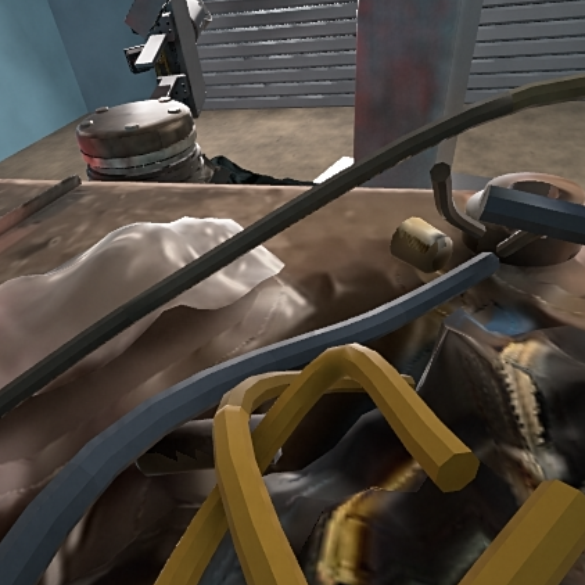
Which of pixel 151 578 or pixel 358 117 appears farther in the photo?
pixel 358 117

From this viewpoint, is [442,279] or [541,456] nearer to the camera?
[541,456]

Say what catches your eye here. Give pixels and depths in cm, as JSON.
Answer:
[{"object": "round metal cover", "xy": [118, 131], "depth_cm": 40.5}]

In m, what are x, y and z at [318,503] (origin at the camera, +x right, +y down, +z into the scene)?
(0.004, 0.035, 0.067)

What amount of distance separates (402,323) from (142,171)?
38.5cm

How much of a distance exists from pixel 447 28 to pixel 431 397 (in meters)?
0.686

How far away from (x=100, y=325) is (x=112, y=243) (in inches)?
2.75

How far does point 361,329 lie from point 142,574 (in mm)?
62

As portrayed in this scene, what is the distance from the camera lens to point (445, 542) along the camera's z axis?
0.186 ft

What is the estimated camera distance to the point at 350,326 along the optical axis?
94 millimetres

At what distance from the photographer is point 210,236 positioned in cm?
14.6

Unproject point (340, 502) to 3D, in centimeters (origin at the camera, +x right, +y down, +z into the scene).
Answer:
(0.7, 3.3, 6.4)

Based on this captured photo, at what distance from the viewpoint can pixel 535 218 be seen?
7.6 cm

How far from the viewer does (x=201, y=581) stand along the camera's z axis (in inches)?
2.38

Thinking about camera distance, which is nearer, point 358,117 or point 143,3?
point 143,3

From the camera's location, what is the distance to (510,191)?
7.8 cm

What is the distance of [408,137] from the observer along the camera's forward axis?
0.077 meters

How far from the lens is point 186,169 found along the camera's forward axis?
0.442 meters
